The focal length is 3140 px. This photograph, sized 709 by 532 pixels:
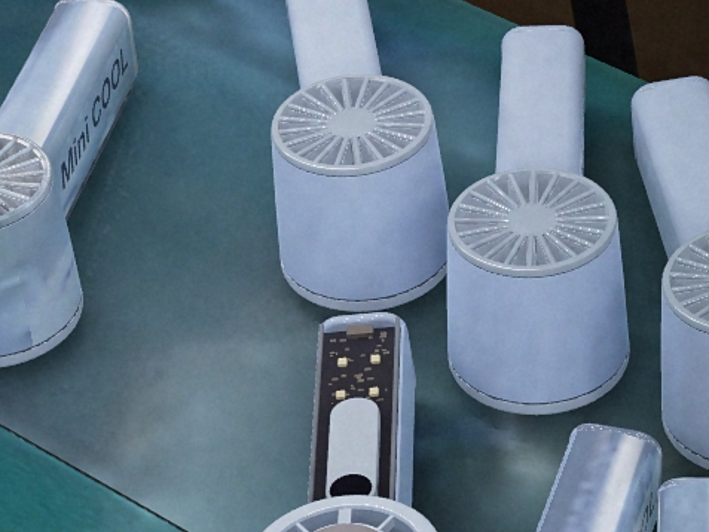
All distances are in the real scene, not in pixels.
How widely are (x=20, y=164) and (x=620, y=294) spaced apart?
0.668ft

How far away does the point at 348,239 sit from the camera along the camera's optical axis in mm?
1036

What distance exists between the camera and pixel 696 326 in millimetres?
961

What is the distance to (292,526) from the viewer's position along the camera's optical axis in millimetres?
926

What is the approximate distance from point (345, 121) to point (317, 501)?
161 millimetres

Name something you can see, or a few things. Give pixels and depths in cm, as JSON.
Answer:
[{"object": "pale blue fan", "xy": [329, 234], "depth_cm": 103.6}]

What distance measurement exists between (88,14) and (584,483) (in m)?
0.290

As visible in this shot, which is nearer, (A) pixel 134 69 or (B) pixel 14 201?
(B) pixel 14 201

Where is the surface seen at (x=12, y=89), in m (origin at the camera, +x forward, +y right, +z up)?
(1.101, -0.120, 0.062)

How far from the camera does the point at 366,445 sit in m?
0.962

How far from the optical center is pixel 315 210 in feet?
3.389

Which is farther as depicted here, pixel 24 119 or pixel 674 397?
pixel 24 119

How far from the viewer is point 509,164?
1046 mm

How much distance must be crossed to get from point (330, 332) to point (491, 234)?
0.204 feet

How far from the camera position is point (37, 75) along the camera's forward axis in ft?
3.620

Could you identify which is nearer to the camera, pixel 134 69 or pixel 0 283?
pixel 0 283

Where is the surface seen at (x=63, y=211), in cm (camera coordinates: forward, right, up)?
(105.0, -9.7, 1.8)

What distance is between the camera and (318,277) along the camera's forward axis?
1050mm
